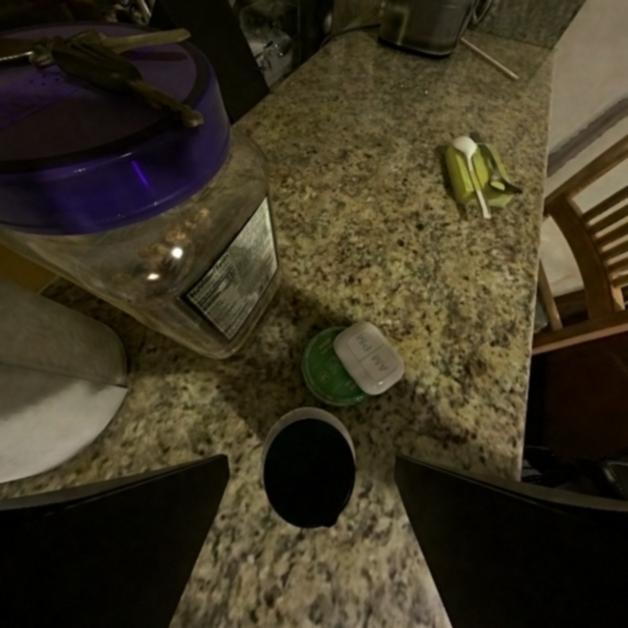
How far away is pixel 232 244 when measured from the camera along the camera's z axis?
0.133 m

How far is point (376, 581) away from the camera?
16.0 centimetres

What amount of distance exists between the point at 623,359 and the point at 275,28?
1577 millimetres

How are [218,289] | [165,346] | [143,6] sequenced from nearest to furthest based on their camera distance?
[218,289] < [165,346] < [143,6]

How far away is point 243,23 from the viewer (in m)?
0.603

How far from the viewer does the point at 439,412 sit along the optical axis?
20.7cm

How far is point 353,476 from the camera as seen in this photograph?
0.314 feet

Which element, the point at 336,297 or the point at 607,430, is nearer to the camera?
the point at 336,297

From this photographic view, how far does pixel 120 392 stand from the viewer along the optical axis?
0.194 metres

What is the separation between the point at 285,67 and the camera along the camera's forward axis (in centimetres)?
60.0

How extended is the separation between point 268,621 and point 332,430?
163 mm

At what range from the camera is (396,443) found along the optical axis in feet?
0.640

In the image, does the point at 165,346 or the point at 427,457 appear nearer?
the point at 427,457

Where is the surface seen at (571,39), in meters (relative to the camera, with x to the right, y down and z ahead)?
(0.626, -0.666, 0.547)

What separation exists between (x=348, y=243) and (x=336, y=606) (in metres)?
0.316

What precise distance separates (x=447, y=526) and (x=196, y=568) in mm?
198

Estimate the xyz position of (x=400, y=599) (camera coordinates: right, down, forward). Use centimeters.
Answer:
(6.0, 19.8, 15.6)
